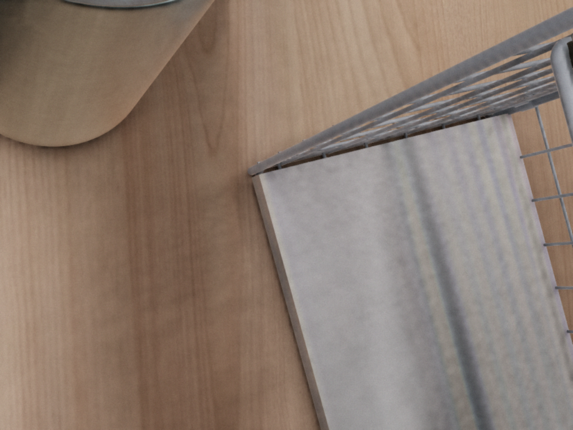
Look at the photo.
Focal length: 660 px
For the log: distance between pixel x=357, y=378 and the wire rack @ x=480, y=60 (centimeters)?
19.3 centimeters

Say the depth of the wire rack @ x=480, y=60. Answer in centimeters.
16.0 centimeters

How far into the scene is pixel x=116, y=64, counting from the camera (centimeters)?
18.0 centimeters

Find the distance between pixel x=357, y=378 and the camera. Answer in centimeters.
31.4 centimeters

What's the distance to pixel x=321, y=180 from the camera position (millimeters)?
317 millimeters

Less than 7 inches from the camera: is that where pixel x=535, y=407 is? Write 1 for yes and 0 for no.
0

